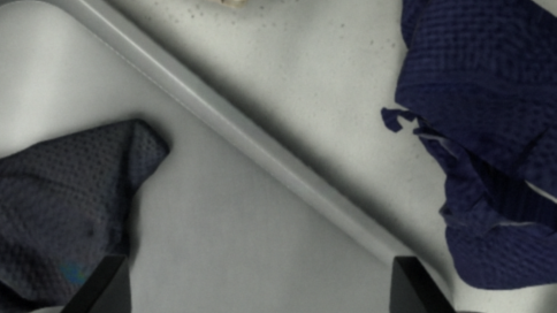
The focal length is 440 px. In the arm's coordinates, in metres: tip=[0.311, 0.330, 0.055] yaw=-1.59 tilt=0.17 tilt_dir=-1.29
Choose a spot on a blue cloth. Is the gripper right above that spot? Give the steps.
Blue cloth: at (497, 235)
Spot straight below the gripper: (227, 169)
Offset right in the image ~ 0.165 m
Offset up in the image ~ -0.035 m
Image right, in the arm's axes = (cos(yaw), sin(yaw)) = (cos(-1.59), sin(-1.59)) = (-0.019, -1.000)
Image up, in the arm's axes = (-sin(yaw), cos(yaw)) = (1.000, -0.019)
Move = offset right * image right + offset up * image up = 0.165 * (-0.019, -1.000) + (-0.035) * (1.000, -0.019) = (-0.038, -0.164) m
Target = tip + move = (0.311, 0.330) + (-0.038, -0.164) = (0.273, 0.166) m
Length of the move = sqrt((-0.038)**2 + (-0.164)**2) = 0.168 m
Lined up (within 0.02 m)? 0.168 >= 0.02, so no
